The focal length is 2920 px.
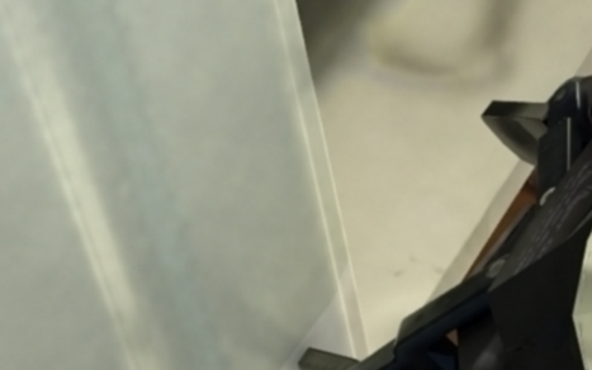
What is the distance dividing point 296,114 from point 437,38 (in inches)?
13.16

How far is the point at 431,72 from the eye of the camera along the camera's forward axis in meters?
1.070

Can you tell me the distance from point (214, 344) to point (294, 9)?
0.329 feet

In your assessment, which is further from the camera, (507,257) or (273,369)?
(273,369)

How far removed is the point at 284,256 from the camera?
78.5cm

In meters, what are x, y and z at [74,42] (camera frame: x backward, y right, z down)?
(-0.640, -0.048, -0.031)

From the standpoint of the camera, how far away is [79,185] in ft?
2.196

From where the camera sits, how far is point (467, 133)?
1.055 meters

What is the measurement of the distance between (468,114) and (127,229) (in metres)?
0.369

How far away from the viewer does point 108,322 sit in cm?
71.1

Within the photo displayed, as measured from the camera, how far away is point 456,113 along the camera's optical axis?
41.71 inches

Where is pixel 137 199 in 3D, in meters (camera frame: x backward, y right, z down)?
(-0.701, -0.038, 0.003)

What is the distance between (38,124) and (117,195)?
62mm

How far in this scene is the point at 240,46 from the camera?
70.1cm

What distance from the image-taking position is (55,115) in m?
0.644

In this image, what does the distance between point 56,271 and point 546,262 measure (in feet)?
0.389

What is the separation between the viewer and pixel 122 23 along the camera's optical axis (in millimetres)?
646

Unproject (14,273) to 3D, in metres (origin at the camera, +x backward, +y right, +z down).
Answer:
(-0.657, -0.063, 0.020)

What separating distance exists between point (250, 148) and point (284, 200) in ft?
0.122
